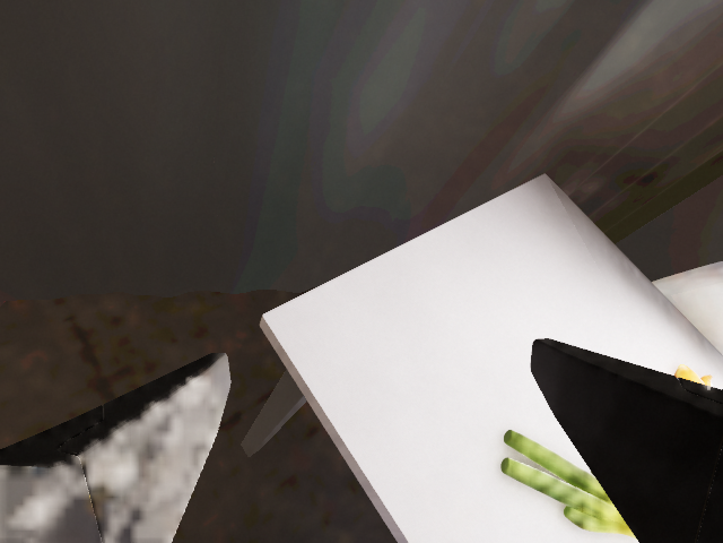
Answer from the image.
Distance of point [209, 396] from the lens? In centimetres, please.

About 9.1 cm

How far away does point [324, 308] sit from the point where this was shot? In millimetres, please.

About 405 mm

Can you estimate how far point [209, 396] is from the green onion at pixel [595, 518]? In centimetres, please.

About 44.0 cm

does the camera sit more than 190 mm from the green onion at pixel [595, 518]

Yes

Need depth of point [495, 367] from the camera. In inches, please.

About 17.5 in

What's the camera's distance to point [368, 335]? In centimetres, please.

About 40.7 cm

